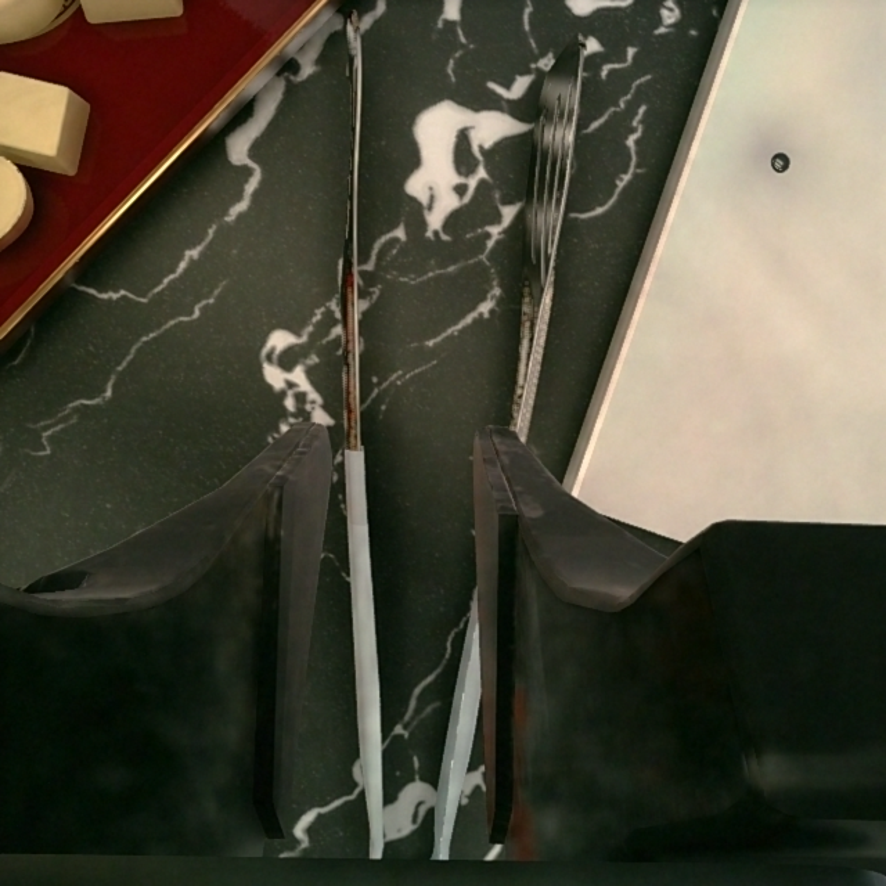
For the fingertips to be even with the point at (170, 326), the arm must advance 8.1 cm.
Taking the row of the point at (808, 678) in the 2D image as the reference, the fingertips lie above it.
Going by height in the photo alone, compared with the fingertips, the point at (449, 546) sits lower.
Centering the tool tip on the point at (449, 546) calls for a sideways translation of 0.8 cm to the right.
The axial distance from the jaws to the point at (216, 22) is 14.9 cm.
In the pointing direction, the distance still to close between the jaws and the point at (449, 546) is 3.3 cm.
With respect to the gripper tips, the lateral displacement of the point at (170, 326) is 7.3 cm to the left.
